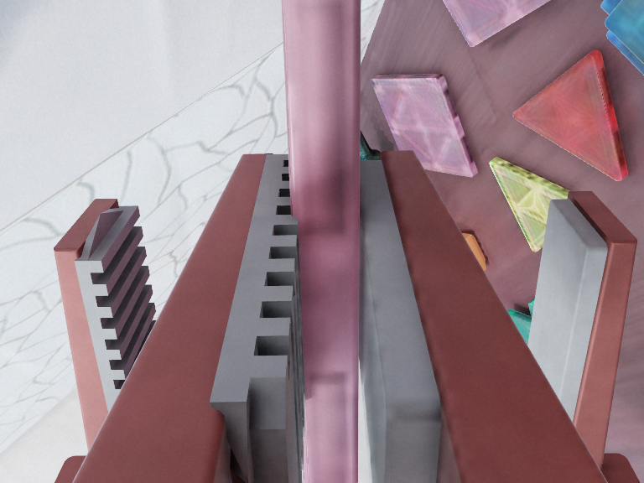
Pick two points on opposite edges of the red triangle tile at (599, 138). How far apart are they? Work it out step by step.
Real span ≈ 6.1 cm
Endpoints: (554, 81), (627, 174)
Span in the image = √((627 − 554)² + (174 − 81)²) = 118 px
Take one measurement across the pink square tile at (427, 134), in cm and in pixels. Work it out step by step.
Real span ≈ 7.5 cm
Endpoints: (406, 74), (440, 171)
Span in the image = √((440 − 406)² + (171 − 74)²) = 103 px
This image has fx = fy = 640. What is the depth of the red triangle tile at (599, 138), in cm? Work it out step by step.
Distance = focal length × real span ÷ span in the image = 640 × 6.1 ÷ 118 = 33.1 cm
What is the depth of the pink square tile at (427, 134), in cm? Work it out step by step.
Distance = focal length × real span ÷ span in the image = 640 × 7.5 ÷ 103 = 46.6 cm
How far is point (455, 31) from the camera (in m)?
0.37
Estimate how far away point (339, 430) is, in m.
0.07
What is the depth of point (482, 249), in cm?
49.1
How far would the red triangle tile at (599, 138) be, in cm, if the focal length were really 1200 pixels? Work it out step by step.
Distance = focal length × real span ÷ span in the image = 1200 × 6.1 ÷ 118 = 62.0 cm
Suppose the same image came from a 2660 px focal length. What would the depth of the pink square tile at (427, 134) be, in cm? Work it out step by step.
Distance = focal length × real span ÷ span in the image = 2660 × 7.5 ÷ 103 = 193.7 cm
